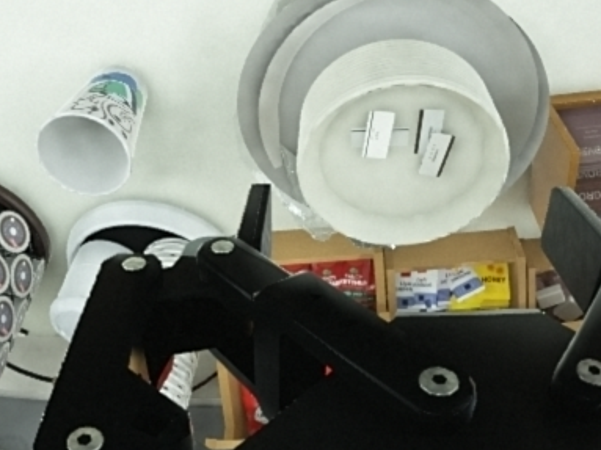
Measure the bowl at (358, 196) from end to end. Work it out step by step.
Actual size ≈ 14.3 cm
Opposite edges: (298, 141), (508, 141)
Size in the image = 508 - 298 = 210 px
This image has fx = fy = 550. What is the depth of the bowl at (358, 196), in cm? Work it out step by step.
Depth = focal length * actual size / size in the image = 550 * 14.3 / 210 = 37.5 cm
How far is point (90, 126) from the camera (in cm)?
50.4
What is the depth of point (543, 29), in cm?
44.6
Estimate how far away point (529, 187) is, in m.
0.565
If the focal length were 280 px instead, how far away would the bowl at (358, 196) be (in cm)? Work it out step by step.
Depth = focal length * actual size / size in the image = 280 * 14.3 / 210 = 19.1 cm
